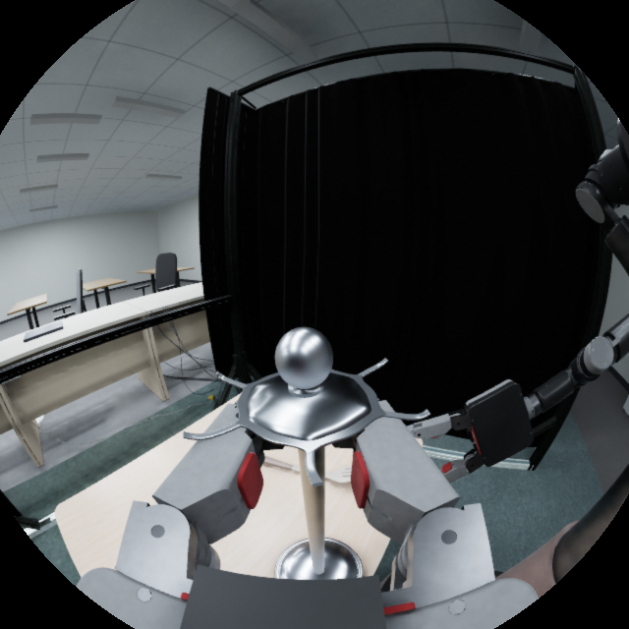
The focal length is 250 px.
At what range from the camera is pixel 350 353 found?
5.163 feet

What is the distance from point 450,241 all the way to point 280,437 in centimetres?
136.7

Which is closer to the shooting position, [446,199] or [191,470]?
[191,470]

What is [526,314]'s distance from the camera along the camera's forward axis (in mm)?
1001

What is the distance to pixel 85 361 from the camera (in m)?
1.145

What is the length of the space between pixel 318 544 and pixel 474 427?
336 mm

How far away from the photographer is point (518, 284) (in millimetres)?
990

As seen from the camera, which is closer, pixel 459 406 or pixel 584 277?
pixel 584 277

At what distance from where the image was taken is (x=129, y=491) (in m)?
0.357

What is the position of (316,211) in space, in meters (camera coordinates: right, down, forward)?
(0.016, -0.664, 1.521)

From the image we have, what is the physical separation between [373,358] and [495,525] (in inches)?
48.93

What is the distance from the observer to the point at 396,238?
128.3 centimetres

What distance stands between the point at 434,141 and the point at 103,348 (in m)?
2.400

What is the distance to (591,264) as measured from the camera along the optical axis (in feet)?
2.358

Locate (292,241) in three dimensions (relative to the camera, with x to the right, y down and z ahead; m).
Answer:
(-0.150, -0.496, 1.637)

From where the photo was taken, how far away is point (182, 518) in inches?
2.37

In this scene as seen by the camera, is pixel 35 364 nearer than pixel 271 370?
Yes

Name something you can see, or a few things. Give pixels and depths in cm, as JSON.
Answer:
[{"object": "utensil stand", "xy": [305, 420], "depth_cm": 11.2}]
